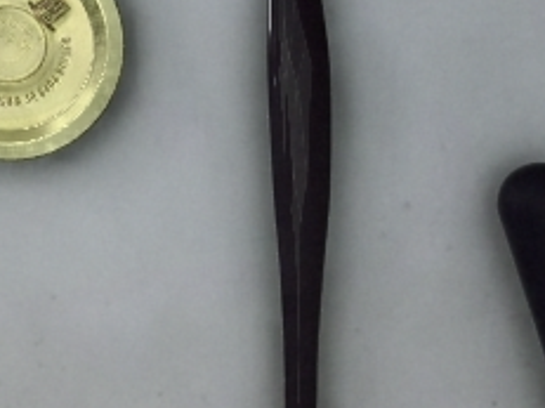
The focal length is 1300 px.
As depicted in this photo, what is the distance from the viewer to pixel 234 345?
15.60 inches

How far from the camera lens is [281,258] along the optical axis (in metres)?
0.381

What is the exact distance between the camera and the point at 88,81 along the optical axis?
0.364 m

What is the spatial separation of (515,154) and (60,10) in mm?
143

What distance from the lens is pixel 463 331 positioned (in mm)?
408

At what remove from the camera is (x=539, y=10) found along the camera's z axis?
39.5cm

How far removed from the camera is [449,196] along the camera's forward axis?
40.0 centimetres

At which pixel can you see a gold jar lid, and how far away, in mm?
(15, 17), 358 mm

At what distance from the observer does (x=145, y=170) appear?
0.382 m

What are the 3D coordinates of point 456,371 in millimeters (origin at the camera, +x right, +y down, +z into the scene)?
(56, 52, 410)

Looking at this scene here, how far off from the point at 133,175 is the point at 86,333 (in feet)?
0.164

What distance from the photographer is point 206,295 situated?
0.392 metres

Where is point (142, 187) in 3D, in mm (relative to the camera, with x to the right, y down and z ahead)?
(-38, -5, 383)

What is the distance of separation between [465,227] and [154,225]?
95mm

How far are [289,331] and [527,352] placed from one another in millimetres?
78
